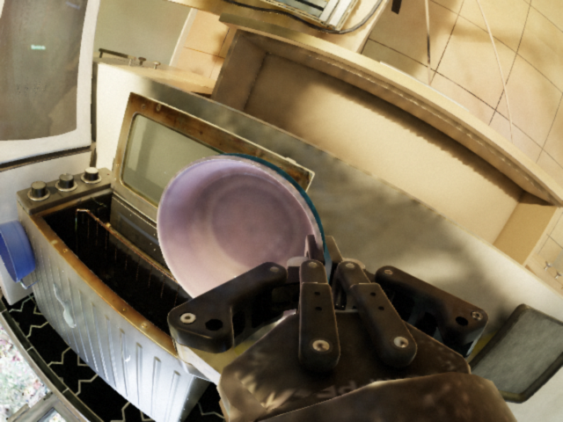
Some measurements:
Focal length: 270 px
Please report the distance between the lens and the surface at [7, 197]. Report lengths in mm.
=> Roughly 338 millimeters.
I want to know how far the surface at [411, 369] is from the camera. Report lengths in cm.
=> Looks like 6.7 centimeters.
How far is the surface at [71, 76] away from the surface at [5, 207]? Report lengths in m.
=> My estimate is 0.306 meters.
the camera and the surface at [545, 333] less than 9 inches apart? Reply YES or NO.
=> NO.
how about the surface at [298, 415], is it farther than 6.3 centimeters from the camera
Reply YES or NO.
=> NO.
